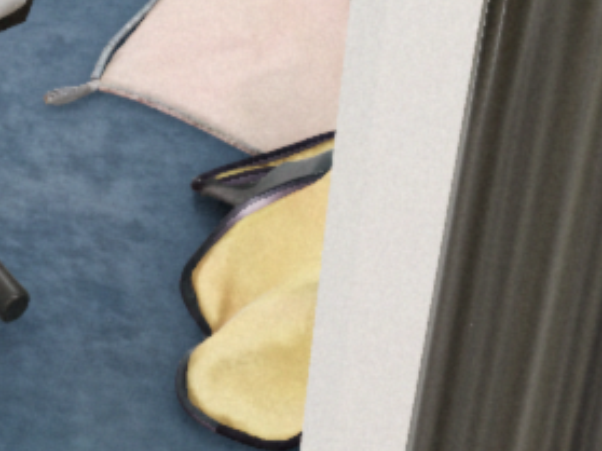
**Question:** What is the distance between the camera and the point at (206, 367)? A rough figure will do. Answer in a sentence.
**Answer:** Along the camera's viewing axis, the point at (206, 367) is 2.4 meters out.

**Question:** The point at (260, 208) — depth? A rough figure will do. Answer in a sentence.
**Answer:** The point at (260, 208) is at a depth of 2.5 meters.

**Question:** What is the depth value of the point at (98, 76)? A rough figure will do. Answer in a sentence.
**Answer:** Measured from the camera, the point at (98, 76) is 2.6 meters away.

